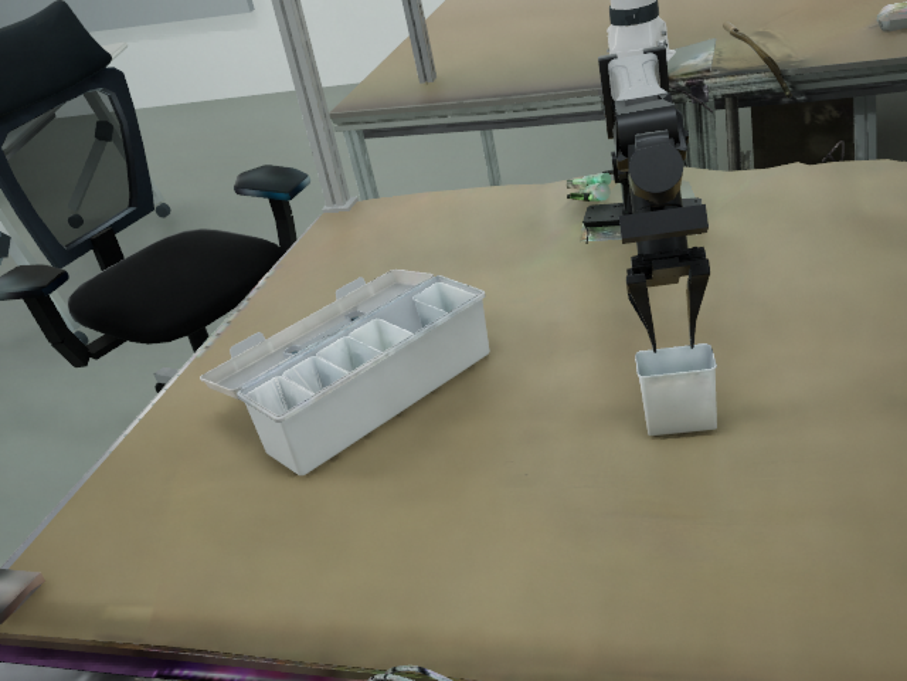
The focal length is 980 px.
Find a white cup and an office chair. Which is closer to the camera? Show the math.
White cup: pixel (679, 369), depth ~ 119.5 cm
Office chair: pixel (172, 298), depth ~ 246.7 cm
Depths: 119.5 < 246.7
Closer to the camera: white cup
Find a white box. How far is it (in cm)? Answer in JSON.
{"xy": [360, 301], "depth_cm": 151.0}
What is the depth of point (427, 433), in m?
1.30
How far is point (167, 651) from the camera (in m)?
1.04
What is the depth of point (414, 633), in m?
1.00
